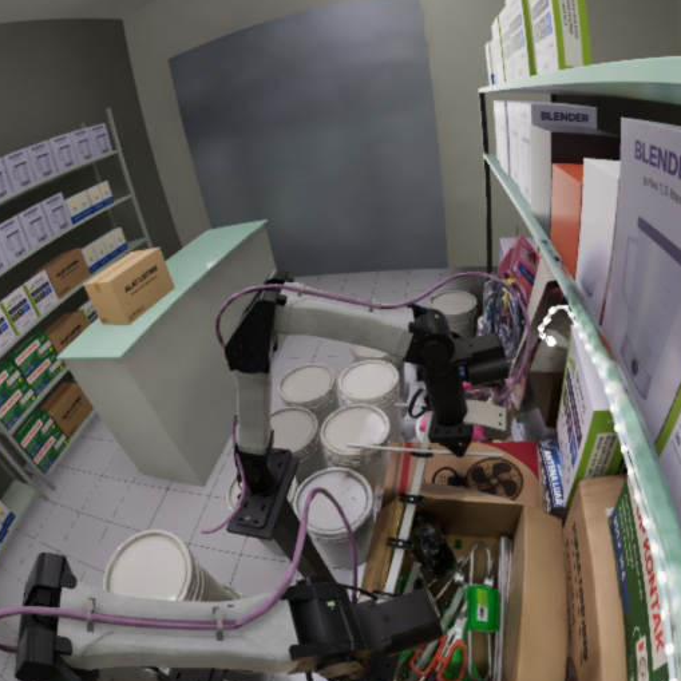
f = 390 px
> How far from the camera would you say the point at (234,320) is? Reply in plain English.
From where the picture was taken, the point at (234,320) is about 2389 mm away.
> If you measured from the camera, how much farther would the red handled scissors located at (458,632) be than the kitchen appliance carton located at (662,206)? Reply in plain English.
The depth of the red handled scissors located at (458,632) exceeds that of the kitchen appliance carton located at (662,206) by 253 mm.
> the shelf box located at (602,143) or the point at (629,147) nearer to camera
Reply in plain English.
Weighing the shelf box located at (602,143) against the point at (629,147) for camera distance, the nearer is the point at (629,147).
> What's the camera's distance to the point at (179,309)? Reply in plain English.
The image puts the point at (179,309) at a depth of 1883 mm.
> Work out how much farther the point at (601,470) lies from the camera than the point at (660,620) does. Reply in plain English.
Relative to the camera, the point at (601,470) is deeper than the point at (660,620) by 292 mm.
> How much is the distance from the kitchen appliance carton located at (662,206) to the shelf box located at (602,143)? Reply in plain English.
The kitchen appliance carton located at (662,206) and the shelf box located at (602,143) sit about 444 mm from each other.
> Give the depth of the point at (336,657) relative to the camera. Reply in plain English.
The estimated depth of the point at (336,657) from the camera is 237 mm.
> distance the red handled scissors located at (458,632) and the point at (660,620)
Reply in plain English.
The Euclidean distance from the red handled scissors located at (458,632) to the point at (660,620) measures 394 mm.
